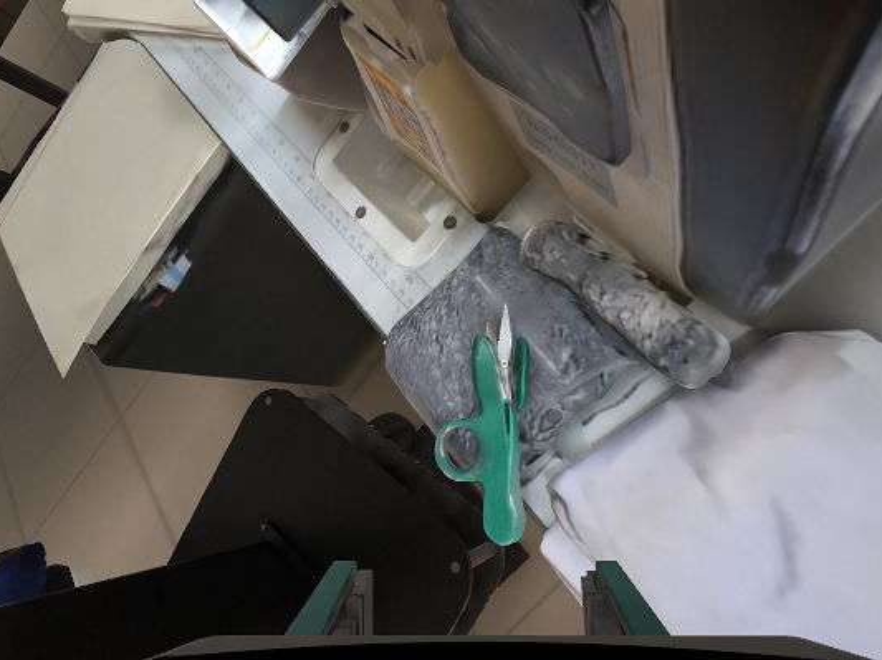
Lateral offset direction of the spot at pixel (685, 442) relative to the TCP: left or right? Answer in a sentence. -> In this image, the spot at pixel (685, 442) sits on the gripper's right.
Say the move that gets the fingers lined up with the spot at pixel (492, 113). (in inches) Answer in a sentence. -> The end effector points straight at the spot at pixel (492, 113) after shifting 0 inches to the right and 6 inches up.
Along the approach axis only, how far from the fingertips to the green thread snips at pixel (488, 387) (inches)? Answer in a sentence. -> Counting only the direction the gripper points, the green thread snips are ahead of the jaw tips by 6 inches.
